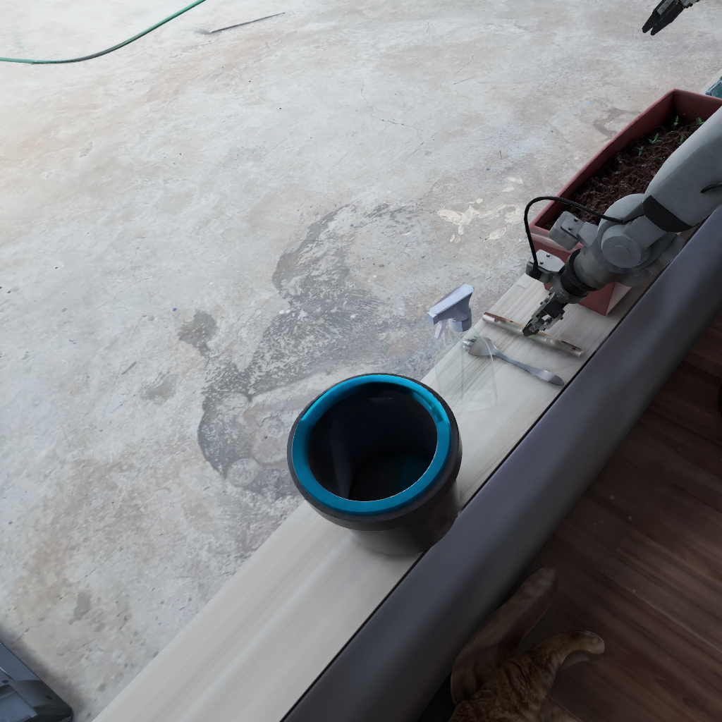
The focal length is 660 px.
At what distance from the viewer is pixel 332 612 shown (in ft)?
3.126

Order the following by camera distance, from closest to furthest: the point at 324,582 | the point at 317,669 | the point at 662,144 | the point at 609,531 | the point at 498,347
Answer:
the point at 317,669 → the point at 324,582 → the point at 498,347 → the point at 662,144 → the point at 609,531

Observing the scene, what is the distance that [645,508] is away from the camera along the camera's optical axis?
1.479m

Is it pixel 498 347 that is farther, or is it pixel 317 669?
pixel 498 347

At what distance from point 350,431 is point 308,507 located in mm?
154

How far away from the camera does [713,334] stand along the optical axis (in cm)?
173.8

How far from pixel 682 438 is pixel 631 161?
0.682m

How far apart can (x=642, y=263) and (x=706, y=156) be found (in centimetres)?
19.7

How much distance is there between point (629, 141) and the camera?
1.291 meters

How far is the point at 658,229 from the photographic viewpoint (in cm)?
81.7

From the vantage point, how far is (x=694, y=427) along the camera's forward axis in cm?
158.0

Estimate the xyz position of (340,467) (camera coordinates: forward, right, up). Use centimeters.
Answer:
(102.1, -3.2, -16.4)

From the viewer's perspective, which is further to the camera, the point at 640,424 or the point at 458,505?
the point at 640,424

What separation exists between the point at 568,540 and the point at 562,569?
0.069 meters

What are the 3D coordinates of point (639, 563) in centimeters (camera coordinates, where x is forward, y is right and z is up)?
(140.7, 59.4, -43.0)

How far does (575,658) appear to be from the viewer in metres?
1.316

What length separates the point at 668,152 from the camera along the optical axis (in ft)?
4.150
